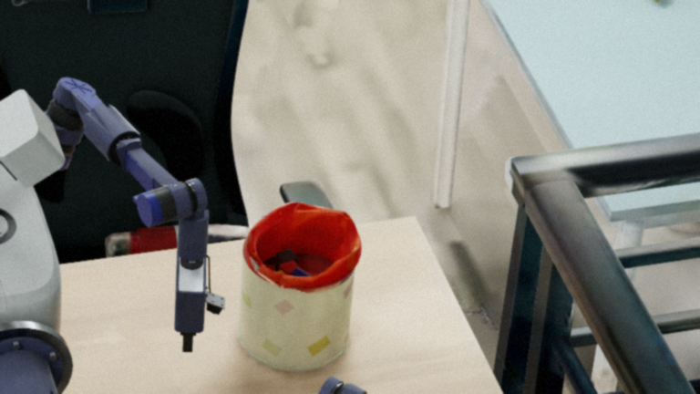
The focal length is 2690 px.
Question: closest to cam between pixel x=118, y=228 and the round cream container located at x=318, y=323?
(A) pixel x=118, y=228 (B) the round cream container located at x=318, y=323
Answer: B

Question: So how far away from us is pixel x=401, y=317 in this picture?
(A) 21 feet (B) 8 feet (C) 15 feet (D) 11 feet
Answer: C

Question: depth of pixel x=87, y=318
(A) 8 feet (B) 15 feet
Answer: B

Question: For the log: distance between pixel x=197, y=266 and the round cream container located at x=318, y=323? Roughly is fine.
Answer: 1 foot

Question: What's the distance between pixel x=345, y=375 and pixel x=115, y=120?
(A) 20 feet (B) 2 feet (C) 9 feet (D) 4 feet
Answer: B

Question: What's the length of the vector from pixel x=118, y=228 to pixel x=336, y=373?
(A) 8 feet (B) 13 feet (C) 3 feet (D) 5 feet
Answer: C

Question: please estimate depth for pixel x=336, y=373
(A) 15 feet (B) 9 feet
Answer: A

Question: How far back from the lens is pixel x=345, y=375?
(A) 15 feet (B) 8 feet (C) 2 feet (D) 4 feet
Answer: A

